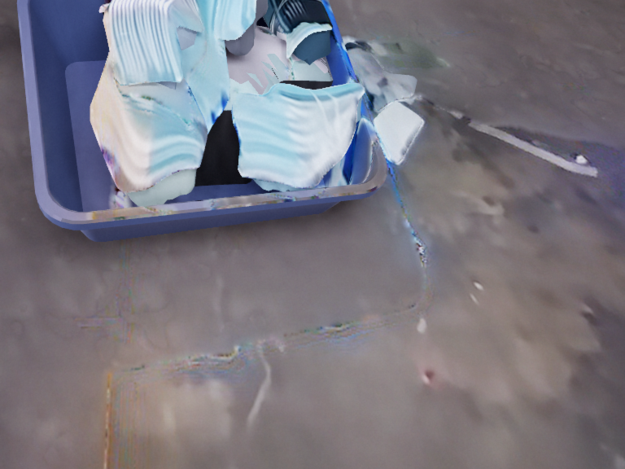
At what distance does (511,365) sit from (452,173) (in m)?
0.458

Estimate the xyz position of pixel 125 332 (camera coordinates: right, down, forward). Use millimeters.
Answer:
(-347, 182, 1232)

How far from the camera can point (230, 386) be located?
4.050 feet

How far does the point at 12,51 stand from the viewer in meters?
1.422

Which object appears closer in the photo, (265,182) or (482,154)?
(265,182)

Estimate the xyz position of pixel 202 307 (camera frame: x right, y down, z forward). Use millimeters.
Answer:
(-214, 141, 1284)

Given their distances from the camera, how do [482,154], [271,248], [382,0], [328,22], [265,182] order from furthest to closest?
[382,0] > [482,154] > [271,248] > [328,22] > [265,182]

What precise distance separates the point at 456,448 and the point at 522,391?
194 mm

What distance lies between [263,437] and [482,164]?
0.822 m

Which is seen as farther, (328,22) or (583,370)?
(583,370)

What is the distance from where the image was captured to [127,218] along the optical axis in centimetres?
109.4

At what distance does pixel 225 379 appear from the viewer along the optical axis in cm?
123.8

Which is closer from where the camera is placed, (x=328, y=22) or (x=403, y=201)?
(x=328, y=22)

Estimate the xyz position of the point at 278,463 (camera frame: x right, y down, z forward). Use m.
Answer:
(-0.061, 0.414, 1.197)

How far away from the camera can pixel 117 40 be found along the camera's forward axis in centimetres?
108.0

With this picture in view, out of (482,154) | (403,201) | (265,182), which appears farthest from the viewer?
(482,154)

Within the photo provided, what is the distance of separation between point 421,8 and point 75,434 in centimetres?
131.8

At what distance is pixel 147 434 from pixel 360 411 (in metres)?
0.395

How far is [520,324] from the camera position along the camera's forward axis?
4.676 ft

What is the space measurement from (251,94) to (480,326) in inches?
26.76

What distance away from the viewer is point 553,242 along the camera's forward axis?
5.031 ft

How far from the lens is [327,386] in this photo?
1.275 meters

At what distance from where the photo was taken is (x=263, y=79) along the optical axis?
3.992ft
